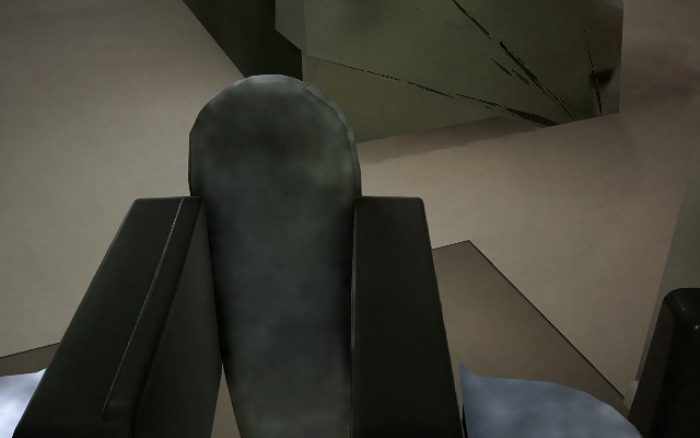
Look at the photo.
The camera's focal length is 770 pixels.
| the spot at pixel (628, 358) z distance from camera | 5.0 ft |
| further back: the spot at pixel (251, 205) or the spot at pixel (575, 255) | the spot at pixel (575, 255) |
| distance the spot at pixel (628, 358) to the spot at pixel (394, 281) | 5.2 ft |
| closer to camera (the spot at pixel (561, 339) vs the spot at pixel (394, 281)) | the spot at pixel (394, 281) |
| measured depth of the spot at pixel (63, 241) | 6.2 ft |
